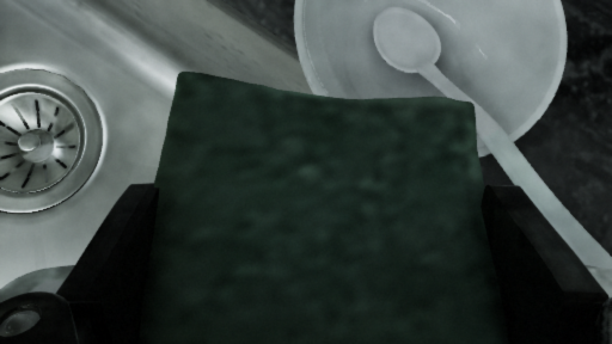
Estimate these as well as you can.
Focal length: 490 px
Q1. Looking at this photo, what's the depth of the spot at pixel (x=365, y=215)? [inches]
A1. 4.1 inches

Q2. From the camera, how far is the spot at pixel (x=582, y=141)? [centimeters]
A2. 26.2 centimeters

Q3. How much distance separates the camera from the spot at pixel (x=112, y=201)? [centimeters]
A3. 37.9 centimeters

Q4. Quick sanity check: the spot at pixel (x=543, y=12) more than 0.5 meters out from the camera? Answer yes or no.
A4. no

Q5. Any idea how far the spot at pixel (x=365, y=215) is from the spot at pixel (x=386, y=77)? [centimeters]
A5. 16.0 centimeters

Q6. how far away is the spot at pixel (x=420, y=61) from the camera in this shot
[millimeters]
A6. 240 millimeters

